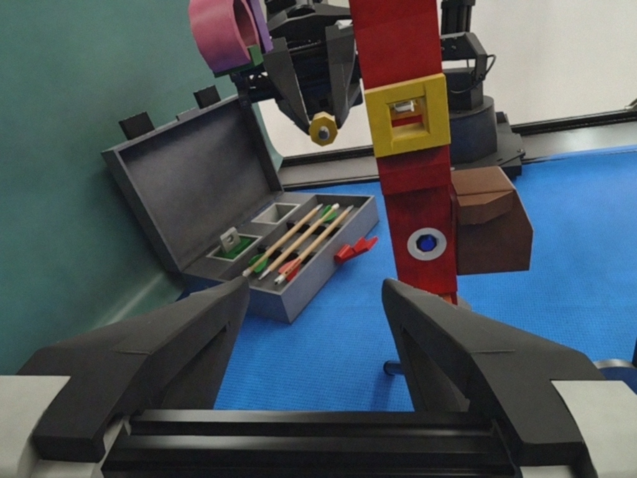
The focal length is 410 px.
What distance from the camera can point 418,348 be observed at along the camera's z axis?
0.133 meters

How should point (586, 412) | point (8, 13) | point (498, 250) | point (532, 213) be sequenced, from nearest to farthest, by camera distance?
point (586, 412), point (498, 250), point (8, 13), point (532, 213)

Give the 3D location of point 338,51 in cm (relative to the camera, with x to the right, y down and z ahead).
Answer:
(1.7, -15.8, 34.3)

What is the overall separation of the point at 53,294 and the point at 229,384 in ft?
0.716

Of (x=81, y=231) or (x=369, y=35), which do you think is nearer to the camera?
(x=369, y=35)

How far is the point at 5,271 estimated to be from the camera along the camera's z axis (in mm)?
396

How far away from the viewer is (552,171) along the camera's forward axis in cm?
60.8

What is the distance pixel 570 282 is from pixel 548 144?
39.9 cm

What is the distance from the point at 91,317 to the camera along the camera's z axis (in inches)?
18.56

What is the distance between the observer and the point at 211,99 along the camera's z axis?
1.934 ft

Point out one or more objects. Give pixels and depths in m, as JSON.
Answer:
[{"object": "red arrow", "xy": [291, 269], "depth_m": 0.486}, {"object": "green arrow", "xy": [257, 262], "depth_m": 0.517}, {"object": "pink ring block", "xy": [239, 50], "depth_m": 0.170}]

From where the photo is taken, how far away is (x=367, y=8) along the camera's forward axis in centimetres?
14.5

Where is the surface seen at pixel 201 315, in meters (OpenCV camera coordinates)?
(-0.033, 0.021, 0.113)

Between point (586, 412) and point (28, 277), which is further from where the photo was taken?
point (28, 277)

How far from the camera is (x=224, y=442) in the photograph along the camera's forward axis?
8.0 centimetres

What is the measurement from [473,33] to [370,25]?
1.812 ft

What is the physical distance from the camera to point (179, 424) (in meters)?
0.084

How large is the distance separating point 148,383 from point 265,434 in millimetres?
27
